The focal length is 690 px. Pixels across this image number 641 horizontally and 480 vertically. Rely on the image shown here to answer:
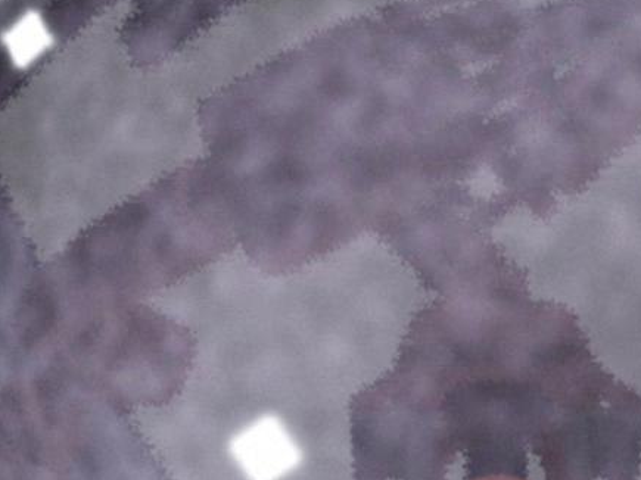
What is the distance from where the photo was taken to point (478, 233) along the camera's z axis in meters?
0.116

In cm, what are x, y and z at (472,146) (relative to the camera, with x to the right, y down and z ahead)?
(2.6, -1.7, 11.8)

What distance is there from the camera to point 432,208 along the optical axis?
118 mm

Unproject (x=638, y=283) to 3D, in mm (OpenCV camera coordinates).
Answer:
(54, 6, 108)

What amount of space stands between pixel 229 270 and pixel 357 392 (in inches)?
1.28

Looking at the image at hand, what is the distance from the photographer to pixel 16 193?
0.141m

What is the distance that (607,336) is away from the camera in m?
0.109

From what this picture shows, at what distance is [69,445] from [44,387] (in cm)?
1.3

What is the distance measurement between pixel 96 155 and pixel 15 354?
0.045 m

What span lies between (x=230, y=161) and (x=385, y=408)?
54mm

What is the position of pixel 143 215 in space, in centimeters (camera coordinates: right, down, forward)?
(-3.5, -0.5, 13.2)

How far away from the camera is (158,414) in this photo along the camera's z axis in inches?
5.06

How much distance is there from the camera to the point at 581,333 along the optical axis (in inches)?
4.34

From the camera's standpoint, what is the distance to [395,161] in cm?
12.1

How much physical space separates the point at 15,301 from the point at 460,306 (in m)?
0.093

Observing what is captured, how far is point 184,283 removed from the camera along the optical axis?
129 mm

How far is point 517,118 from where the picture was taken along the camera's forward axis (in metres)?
0.116

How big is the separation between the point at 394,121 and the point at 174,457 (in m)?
0.075
